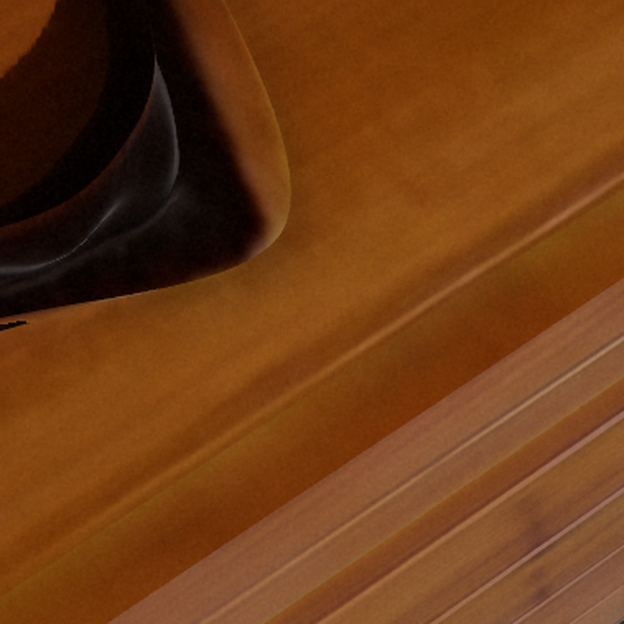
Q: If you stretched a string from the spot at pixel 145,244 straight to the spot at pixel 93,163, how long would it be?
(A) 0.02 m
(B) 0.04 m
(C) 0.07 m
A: B
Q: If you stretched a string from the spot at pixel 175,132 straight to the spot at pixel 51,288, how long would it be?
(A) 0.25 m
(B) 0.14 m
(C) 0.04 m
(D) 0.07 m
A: C
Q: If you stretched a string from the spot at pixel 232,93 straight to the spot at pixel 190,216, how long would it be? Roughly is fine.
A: 0.03 m
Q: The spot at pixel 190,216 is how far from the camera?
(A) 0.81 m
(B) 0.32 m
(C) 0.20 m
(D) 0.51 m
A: D
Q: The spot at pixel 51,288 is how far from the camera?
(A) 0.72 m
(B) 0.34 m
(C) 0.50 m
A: C
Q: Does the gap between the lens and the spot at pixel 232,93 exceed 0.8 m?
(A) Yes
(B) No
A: B
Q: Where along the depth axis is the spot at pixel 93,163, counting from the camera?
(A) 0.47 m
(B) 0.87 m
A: A
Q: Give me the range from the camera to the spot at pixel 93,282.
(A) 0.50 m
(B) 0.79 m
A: A
